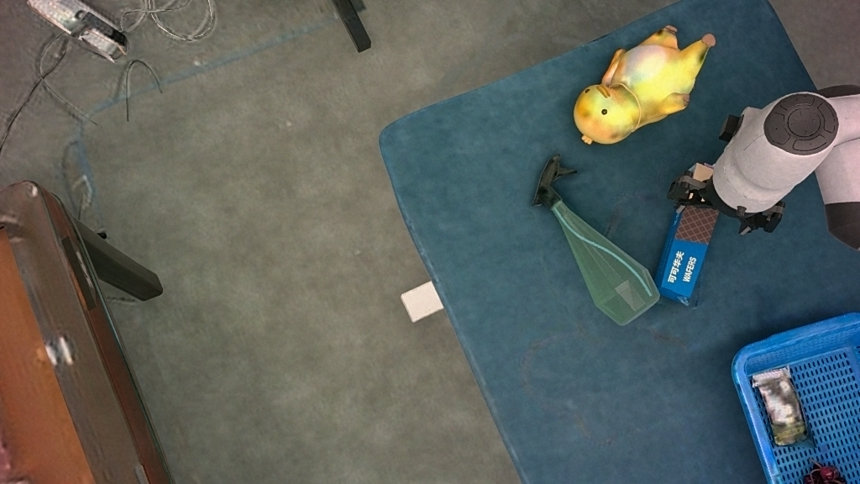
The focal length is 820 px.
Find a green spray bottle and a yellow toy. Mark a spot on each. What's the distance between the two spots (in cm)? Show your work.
Green spray bottle: at (637, 286), depth ~ 115.8 cm
Yellow toy: at (627, 103), depth ~ 122.7 cm
Difference in the image plane ~ 27.0 cm
Depth difference = 122.7 - 115.8 = 6.9 cm
Total distance = sqrt(difference in the image plane**2 + depth difference**2) = sqrt(27.0**2 + 6.9**2) = 27.9 cm
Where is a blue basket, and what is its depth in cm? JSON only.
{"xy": [773, 352], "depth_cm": 115.5}
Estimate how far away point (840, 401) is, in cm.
122.4
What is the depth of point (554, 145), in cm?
128.5
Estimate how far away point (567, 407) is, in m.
1.196
